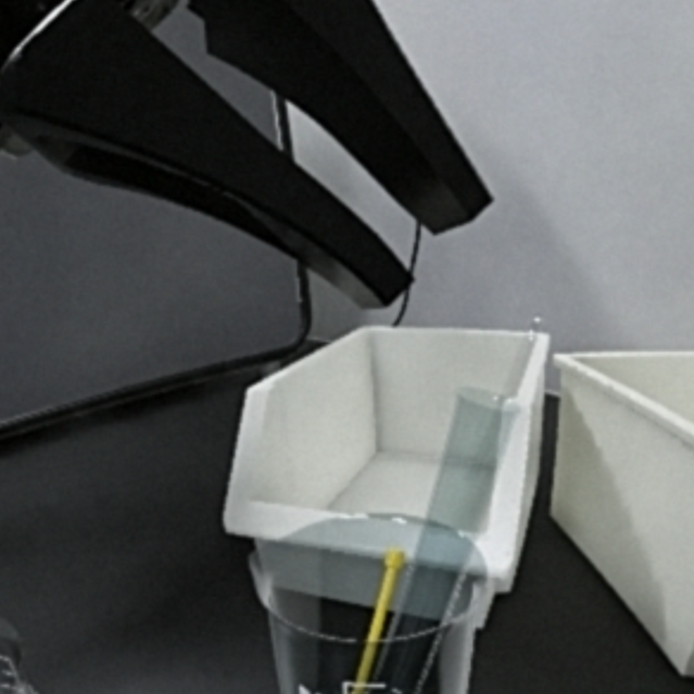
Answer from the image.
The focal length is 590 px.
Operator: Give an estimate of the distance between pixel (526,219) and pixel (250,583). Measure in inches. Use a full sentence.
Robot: The 3D distance between pixel (526,219) and pixel (250,583) comes to 21.0 inches.
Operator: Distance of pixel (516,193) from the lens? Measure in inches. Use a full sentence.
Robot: From the lens, pixel (516,193) is about 27.0 inches away.
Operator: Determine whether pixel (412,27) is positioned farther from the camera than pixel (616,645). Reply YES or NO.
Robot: YES
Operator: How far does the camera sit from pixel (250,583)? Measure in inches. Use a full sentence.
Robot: The range from the camera to pixel (250,583) is 13.2 inches.
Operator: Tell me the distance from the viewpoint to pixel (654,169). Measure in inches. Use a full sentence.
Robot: The depth of pixel (654,169) is 21.3 inches.
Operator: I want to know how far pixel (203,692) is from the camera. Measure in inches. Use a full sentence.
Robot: In this image, the depth of pixel (203,692) is roughly 9.5 inches.
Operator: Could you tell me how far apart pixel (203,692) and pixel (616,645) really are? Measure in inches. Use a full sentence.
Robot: In the real scene, pixel (203,692) and pixel (616,645) are separated by 8.5 inches, point to point.
